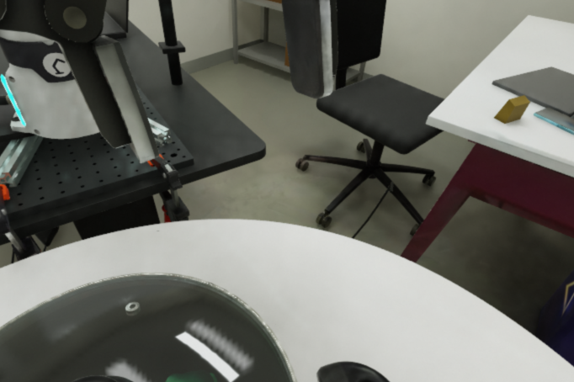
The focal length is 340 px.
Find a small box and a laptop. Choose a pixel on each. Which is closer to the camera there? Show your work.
Small box: pixel (507, 113), depth: about 80.1 cm
Laptop: pixel (567, 92), depth: about 96.1 cm
Depths: 80.1 < 96.1
Closer: small box
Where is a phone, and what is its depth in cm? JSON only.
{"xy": [568, 126], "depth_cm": 80.4}
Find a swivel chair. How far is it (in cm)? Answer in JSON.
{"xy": [376, 102], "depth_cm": 144.0}
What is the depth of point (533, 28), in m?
1.57
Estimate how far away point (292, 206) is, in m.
1.64
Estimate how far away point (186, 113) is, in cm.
71.2
